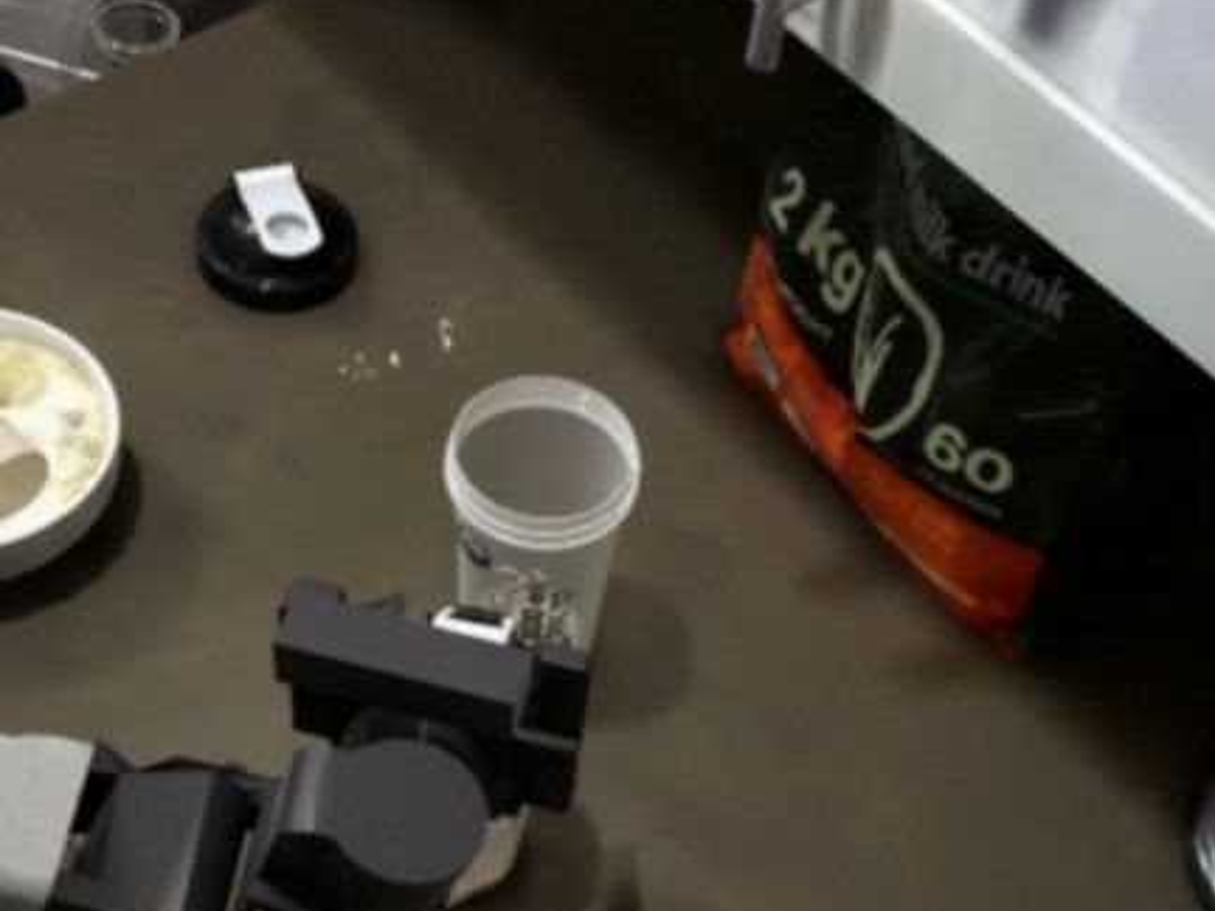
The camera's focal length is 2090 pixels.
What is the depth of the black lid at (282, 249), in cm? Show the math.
Actual size ≈ 9.7 cm
Edges: (214, 196), (339, 294)
Apparent size = √((339 - 214)² + (294 - 196)²) = 159 px
Distance = focal length · actual size / apparent size = 2090 · 9.7 / 159 = 127.5 cm
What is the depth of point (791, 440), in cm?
128.3
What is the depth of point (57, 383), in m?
1.126
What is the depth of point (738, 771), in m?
1.143
